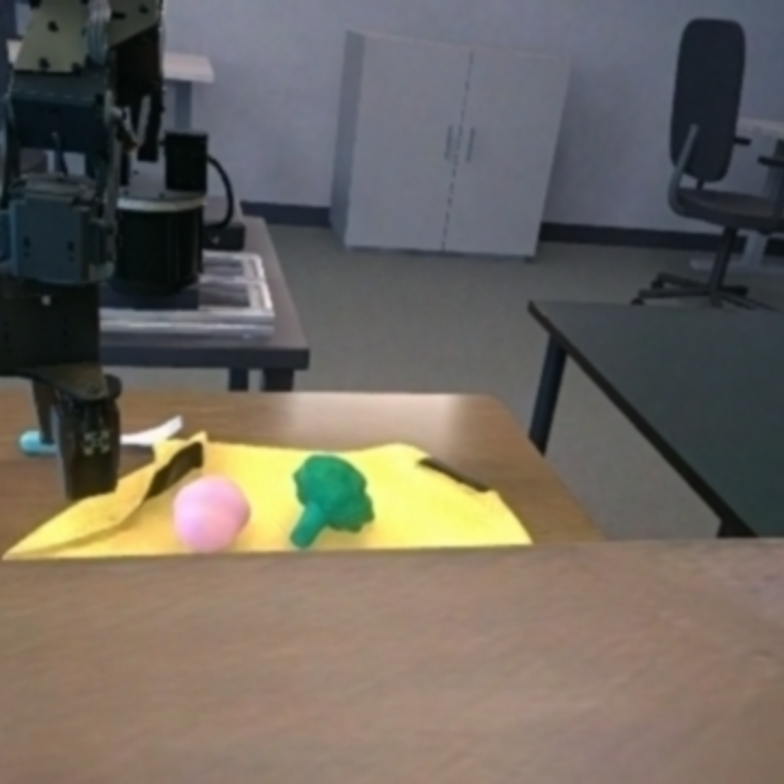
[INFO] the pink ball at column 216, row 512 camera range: 18 inches
